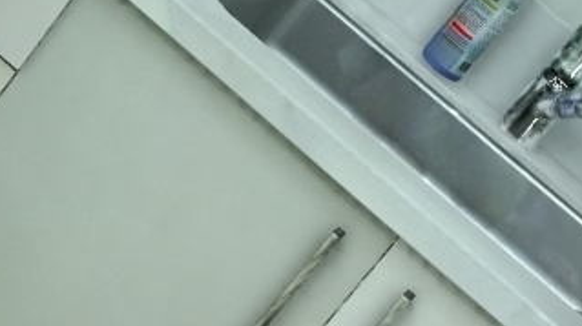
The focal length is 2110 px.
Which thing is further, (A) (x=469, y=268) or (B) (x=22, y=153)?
(B) (x=22, y=153)

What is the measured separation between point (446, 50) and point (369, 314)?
1.885 ft

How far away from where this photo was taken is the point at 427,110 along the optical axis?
9.233ft

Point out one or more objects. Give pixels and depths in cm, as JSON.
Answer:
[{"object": "bottle", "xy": [471, 31], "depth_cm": 281.5}]

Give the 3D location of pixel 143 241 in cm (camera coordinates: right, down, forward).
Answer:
(-17.0, 9.0, 242.8)

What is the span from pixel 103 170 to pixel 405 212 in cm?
36.5

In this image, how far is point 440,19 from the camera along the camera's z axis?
289.8cm

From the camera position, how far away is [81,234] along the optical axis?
2.448 m

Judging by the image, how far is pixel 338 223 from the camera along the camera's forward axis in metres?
2.361

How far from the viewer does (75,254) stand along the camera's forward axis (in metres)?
2.454

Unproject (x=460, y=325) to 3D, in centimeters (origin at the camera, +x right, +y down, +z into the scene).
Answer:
(18.8, 18.0, 234.0)

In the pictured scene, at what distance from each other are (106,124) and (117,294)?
7.82 inches

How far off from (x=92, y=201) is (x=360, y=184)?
0.330 metres

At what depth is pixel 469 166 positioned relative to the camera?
2811 mm

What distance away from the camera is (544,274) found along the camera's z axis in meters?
2.805

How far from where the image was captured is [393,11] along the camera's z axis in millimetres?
2915
